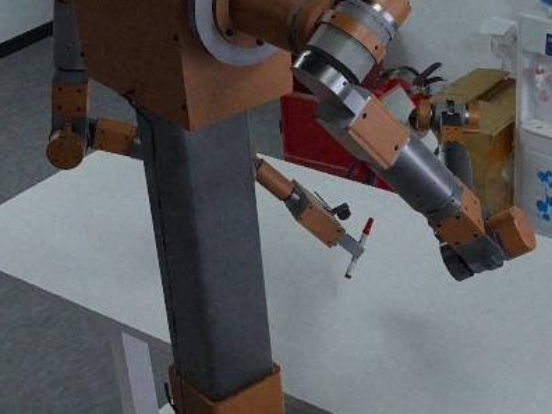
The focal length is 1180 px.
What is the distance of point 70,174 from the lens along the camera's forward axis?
9.452 feet

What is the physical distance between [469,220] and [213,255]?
1.375 feet

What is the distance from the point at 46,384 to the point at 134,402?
47.9 cm

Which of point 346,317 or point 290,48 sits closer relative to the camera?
point 290,48

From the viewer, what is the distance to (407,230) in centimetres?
253.1

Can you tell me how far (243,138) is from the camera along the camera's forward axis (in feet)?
5.51

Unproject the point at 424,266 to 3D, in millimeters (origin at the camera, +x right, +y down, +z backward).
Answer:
(303, 122, -2404)

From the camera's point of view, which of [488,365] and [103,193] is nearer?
[488,365]

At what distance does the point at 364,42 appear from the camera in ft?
4.22

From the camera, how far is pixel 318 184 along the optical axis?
2740 mm

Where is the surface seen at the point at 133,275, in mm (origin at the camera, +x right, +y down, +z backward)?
(-298, 143, -2464)

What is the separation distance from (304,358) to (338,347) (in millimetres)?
69

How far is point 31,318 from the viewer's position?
3.70 metres

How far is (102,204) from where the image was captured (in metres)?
2.74

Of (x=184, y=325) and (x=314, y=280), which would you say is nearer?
(x=184, y=325)

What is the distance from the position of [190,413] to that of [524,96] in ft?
6.71

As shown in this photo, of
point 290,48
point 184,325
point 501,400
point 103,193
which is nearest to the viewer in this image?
point 290,48

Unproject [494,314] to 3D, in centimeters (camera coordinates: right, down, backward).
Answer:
(41.6, 20.5, -224.2)

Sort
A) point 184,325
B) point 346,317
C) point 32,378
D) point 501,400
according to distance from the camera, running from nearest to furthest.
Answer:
point 184,325 → point 501,400 → point 346,317 → point 32,378

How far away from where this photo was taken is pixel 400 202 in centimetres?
263.7

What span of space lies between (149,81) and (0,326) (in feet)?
7.50

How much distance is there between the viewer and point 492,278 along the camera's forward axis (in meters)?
2.35

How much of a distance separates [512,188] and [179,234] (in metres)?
2.29
